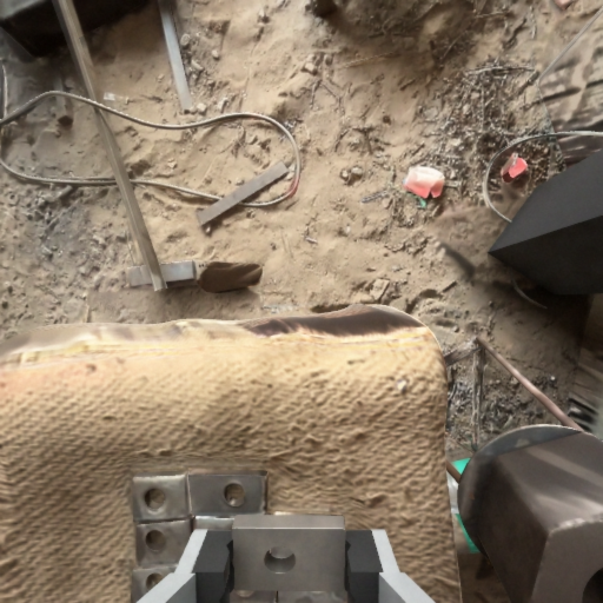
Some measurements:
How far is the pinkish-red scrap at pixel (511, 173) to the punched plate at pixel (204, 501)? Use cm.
The distance is about 64.2 centimeters.

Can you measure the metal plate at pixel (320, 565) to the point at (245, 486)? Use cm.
They're about 7.6 centimeters apart.

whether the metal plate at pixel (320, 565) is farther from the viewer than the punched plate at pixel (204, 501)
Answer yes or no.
no

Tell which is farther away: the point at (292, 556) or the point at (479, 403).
I think the point at (479, 403).

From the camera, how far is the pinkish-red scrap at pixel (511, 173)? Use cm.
Somewhere near 50.6 centimeters.

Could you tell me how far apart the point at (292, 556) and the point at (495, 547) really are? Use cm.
Looks like 25.3 centimeters.

